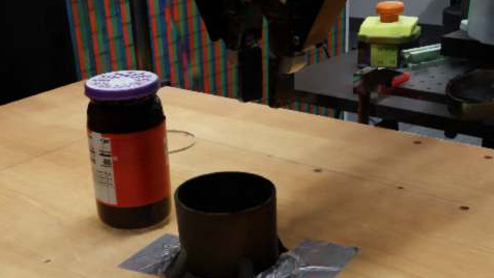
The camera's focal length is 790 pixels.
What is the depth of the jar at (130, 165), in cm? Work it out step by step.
Actual size ≈ 11.8 cm
Edges: (123, 100), (137, 230)
Apparent size = √((137 - 123)² + (230 - 100)²) = 131 px
Distance = focal length · actual size / apparent size = 790 · 11.8 / 131 = 71.2 cm
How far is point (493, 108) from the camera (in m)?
0.934
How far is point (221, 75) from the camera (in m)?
1.808
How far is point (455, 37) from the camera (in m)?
1.087
